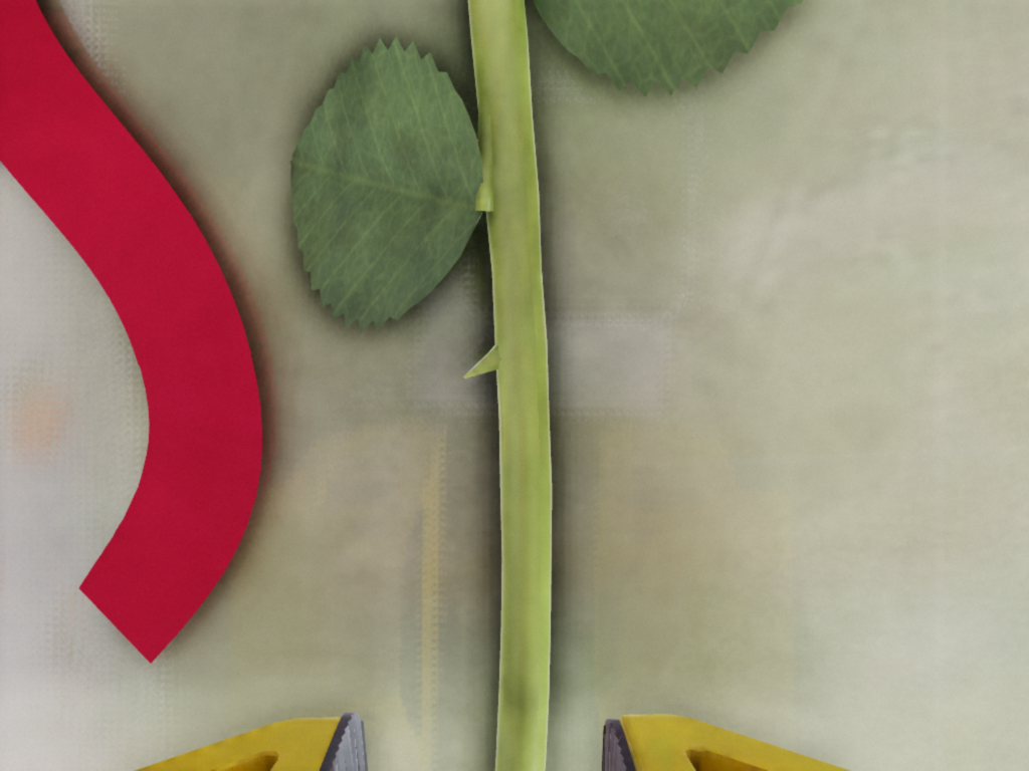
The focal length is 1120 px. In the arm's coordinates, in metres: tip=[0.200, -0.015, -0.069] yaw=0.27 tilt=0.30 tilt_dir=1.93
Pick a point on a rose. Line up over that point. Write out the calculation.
Rose: pixel (363, 171)
Spot straight below the gripper: (496, 690)
Gap right in the picture ≈ -0.011 m
Gap up in the picture ≈ 0.050 m
Picture right, in the arm's axes = (cos(yaw), sin(yaw)) = (cos(0.27), sin(0.27)) = (0.964, 0.267)
Picture up, in the arm's axes = (-sin(yaw), cos(yaw)) = (-0.267, 0.964)
Move = gap right × picture right + gap up × picture up = -0.011 × (0.964, 0.267) + 0.050 × (-0.267, 0.964) = (-0.024, 0.045) m
Target = tip + move = (0.200, -0.015) + (-0.024, 0.045) = (0.176, 0.030) m
Length of the move = √((-0.024)² + 0.045²) = 0.051 m
Already lined up (within 0.02 m)? 0.051 ≥ 0.02, so no
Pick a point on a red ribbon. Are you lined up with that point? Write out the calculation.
Red ribbon: pixel (117, 230)
Spot straight below the gripper: (496, 690)
Gap right in the picture ≈ -0.034 m
Gap up in the picture ≈ 0.045 m
Picture right, in the arm's axes = (cos(yaw), sin(yaw)) = (cos(0.27), sin(0.27)) = (0.964, 0.267)
Picture up, in the arm's axes = (-sin(yaw), cos(yaw)) = (-0.267, 0.964)
Move = gap right × picture right + gap up × picture up = -0.034 × (0.964, 0.267) + 0.045 × (-0.267, 0.964) = (-0.045, 0.034) m
Target = tip + move = (0.200, -0.015) + (-0.045, 0.034) = (0.155, 0.019) m
Length of the move = √((-0.045)² + 0.034²) = 0.056 m
Lined up (within 0.02 m)? 0.056 ≥ 0.02, so no
